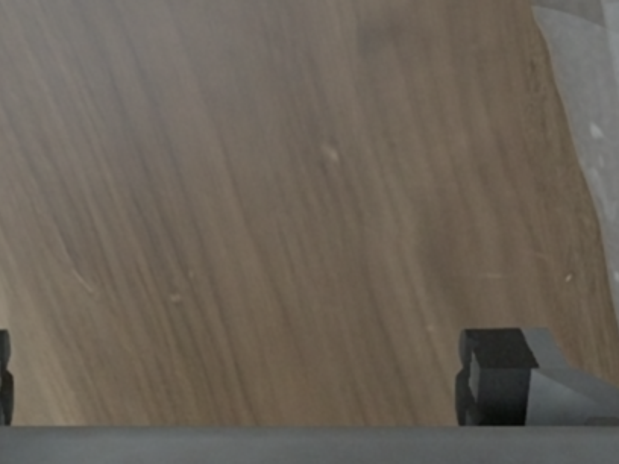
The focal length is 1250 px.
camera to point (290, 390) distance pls It's roughly 45.1 centimetres from the lens.
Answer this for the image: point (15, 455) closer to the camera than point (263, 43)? yes
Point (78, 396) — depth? Its depth is about 44.6 centimetres.
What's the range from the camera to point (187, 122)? I'd say 40.8 centimetres.
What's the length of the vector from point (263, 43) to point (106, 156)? The distance is about 6.4 centimetres.
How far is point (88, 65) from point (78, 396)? It's about 12.3 centimetres.
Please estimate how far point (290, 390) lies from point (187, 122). roughly 10.8 centimetres
